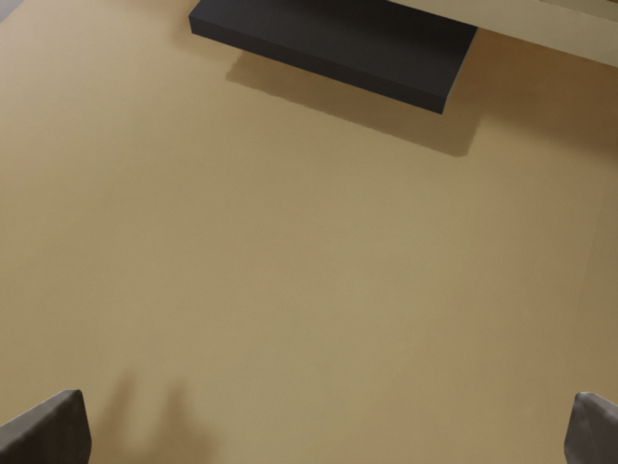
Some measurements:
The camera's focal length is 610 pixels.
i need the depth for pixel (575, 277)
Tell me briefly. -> Looking through the camera, pixel (575, 277) is about 63.0 cm away.
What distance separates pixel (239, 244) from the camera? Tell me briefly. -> The distance from the camera to pixel (239, 244) is 64.8 cm.
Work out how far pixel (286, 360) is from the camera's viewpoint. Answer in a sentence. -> The distance from the camera to pixel (286, 360) comes out to 58.2 cm.
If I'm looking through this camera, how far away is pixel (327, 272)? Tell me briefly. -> The camera is separated from pixel (327, 272) by 63.1 cm.
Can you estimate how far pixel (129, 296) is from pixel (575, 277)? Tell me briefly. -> The distance of pixel (575, 277) from pixel (129, 296) is about 46.0 cm.
